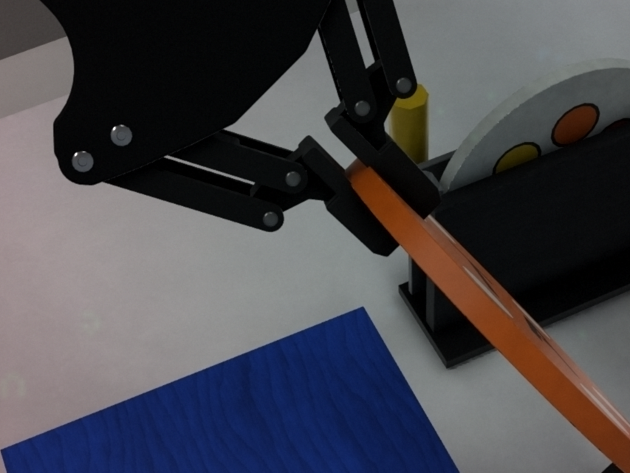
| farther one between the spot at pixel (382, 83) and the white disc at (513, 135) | the white disc at (513, 135) |
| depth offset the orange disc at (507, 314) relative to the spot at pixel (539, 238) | -229 mm |
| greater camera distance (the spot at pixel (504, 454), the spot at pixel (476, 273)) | the spot at pixel (504, 454) |
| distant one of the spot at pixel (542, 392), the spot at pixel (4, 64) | the spot at pixel (4, 64) |
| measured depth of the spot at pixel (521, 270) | 482 mm |
